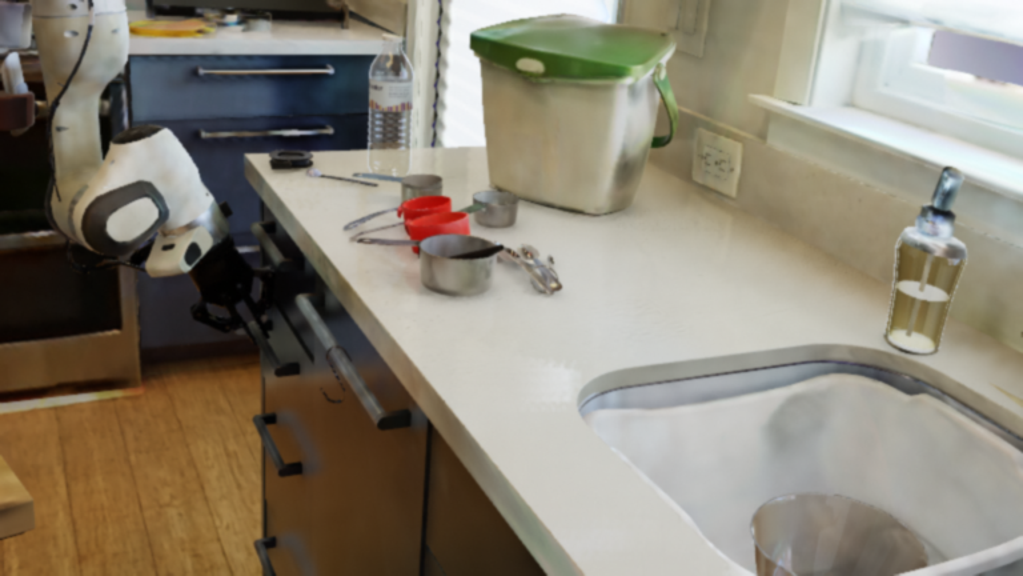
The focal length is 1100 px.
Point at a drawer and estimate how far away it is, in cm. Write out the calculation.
Pixel: (252, 78)
Edge pixels: (253, 55), (253, 117)
Size in the image = 117 - 55 = 62 px
Physical size ~ 15.4 cm
Depth = focal length * physical size / size in the image = 1100 * 15.4 / 62 = 273.2 cm
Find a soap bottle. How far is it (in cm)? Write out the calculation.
Pixel: (929, 252)
Edge pixels: (916, 354), (944, 168)
Size in the image = sqrt((944 - 916)**2 + (354 - 168)**2) = 188 px
Physical size ~ 19.2 cm
Depth = focal length * physical size / size in the image = 1100 * 19.2 / 188 = 112.3 cm
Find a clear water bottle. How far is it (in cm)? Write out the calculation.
Pixel: (386, 146)
Edge pixels: (369, 108), (412, 109)
Size in the image = sqrt((412 - 369)**2 + (109 - 108)**2) = 43 px
Physical size ~ 6.2 cm
Depth = focal length * physical size / size in the image = 1100 * 6.2 / 43 = 158.6 cm
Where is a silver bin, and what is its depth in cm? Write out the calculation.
Pixel: (565, 70)
Edge pixels: (483, 118), (677, 111)
Size in the image = sqrt((677 - 483)**2 + (118 - 111)**2) = 194 px
Physical size ~ 27.2 cm
Depth = focal length * physical size / size in the image = 1100 * 27.2 / 194 = 154.2 cm
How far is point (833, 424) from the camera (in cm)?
114.8
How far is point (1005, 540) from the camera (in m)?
0.992
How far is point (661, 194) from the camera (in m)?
1.637
